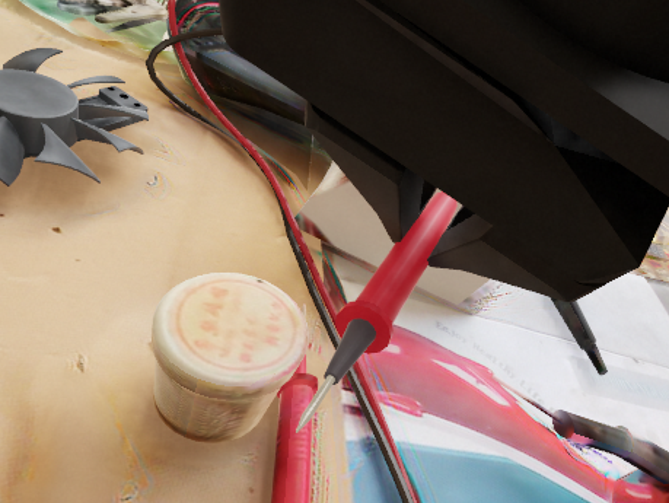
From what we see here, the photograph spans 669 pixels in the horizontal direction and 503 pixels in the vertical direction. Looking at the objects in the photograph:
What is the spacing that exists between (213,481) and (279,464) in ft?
0.07

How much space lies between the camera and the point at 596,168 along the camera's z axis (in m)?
0.07

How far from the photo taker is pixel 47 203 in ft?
0.70

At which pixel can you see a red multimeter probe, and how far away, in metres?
(395, 285), 0.125 metres

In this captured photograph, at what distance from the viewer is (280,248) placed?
0.808 feet

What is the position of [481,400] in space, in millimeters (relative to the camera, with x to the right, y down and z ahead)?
(70, 71, 227)

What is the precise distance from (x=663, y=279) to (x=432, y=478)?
0.34 metres

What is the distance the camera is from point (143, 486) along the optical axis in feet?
0.49

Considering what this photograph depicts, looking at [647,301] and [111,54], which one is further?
[647,301]

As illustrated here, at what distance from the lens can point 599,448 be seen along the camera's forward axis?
7.03 inches

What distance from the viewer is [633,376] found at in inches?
11.36

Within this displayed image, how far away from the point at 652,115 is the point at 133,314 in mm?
179

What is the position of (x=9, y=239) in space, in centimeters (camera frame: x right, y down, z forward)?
(-11.3, -0.3, 19.6)

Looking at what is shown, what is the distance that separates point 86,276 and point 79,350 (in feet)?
0.11

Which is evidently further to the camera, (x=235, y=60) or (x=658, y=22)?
(x=235, y=60)

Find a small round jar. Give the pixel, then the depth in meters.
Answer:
(258, 330), 0.153 meters

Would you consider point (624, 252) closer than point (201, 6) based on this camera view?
Yes

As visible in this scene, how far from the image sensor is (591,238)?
0.07 m

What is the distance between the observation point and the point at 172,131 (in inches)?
11.07
